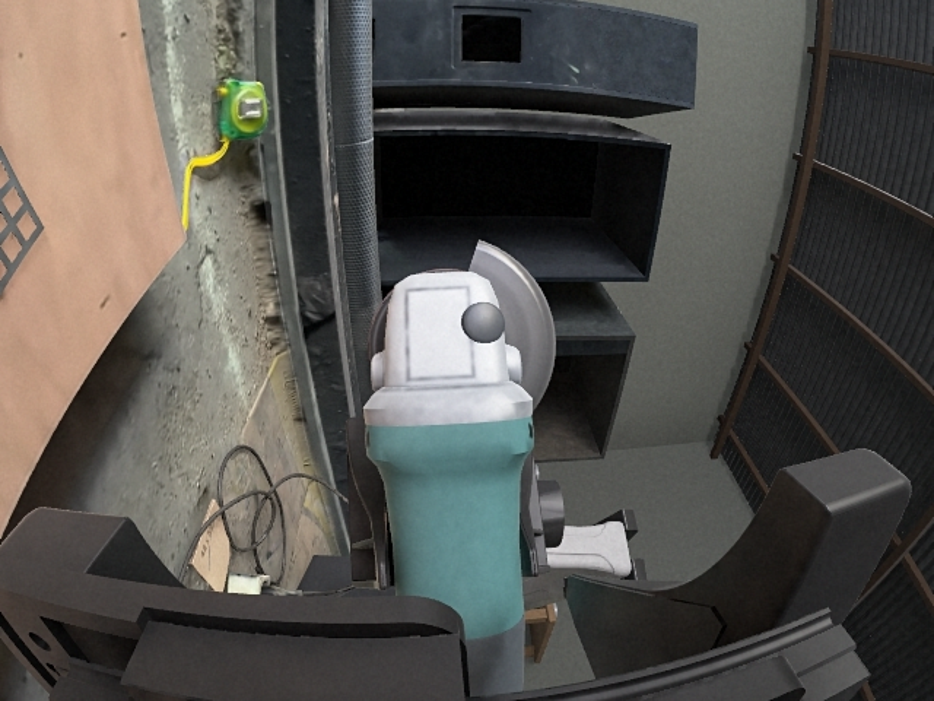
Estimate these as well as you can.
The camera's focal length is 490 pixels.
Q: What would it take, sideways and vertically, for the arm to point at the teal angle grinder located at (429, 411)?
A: left: 0.7 cm, up: 4.7 cm
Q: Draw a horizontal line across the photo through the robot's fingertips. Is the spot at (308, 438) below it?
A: no
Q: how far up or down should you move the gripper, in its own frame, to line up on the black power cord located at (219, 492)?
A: down: 16.3 cm
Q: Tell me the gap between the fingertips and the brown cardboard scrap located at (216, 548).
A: 38.7 cm
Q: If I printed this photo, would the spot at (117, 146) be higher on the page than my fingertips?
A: yes
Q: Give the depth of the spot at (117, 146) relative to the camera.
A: 20.5 cm
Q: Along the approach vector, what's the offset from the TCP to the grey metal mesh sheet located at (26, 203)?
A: 6.1 cm
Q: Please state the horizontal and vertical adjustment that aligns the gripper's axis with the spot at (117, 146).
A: left: 18.2 cm, up: 16.1 cm
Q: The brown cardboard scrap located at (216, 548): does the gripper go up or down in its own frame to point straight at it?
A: down
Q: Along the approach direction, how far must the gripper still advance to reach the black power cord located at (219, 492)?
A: 27.0 cm
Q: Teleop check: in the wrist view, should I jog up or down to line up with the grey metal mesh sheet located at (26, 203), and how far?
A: up: 13.6 cm
